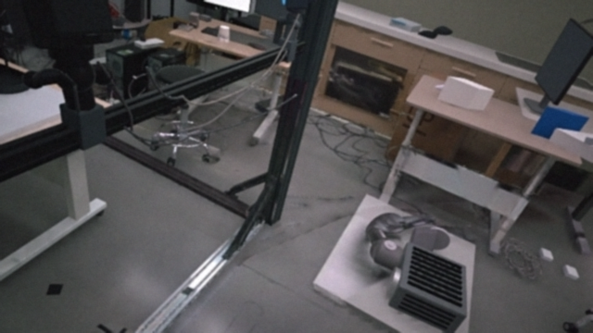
Q: Which lies at a shorter distance from the camera: the spot at (x=236, y=41) or the spot at (x=279, y=215)?
A: spot at (x=279, y=215)
Q: Which lies at a shorter distance from the camera: the spot at (x=80, y=3) or the spot at (x=283, y=154)?
A: spot at (x=80, y=3)
Q: Which lies at a shorter distance from the camera: the spot at (x=203, y=138) or the spot at (x=157, y=99)?
A: spot at (x=157, y=99)
